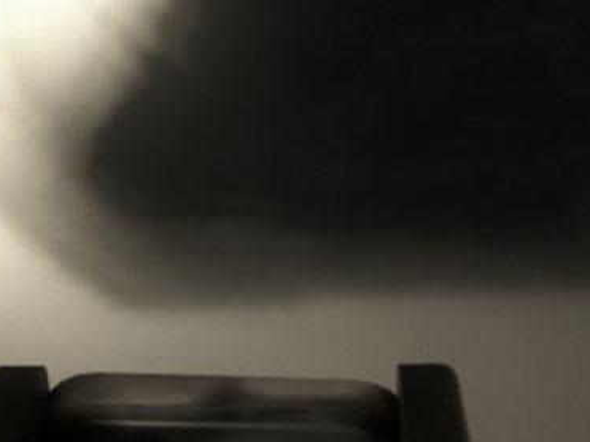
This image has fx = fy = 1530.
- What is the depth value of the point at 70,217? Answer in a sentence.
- I'd estimate 23.6 centimetres.
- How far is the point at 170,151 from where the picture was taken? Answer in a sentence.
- Its depth is about 23.0 centimetres.
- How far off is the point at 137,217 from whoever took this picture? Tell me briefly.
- About 23.6 centimetres.
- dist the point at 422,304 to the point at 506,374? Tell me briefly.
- Roughly 1.9 centimetres in a straight line.
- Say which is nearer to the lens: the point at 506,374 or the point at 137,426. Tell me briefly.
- Going with the point at 137,426.
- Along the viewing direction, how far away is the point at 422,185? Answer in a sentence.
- I'd estimate 23.2 centimetres.
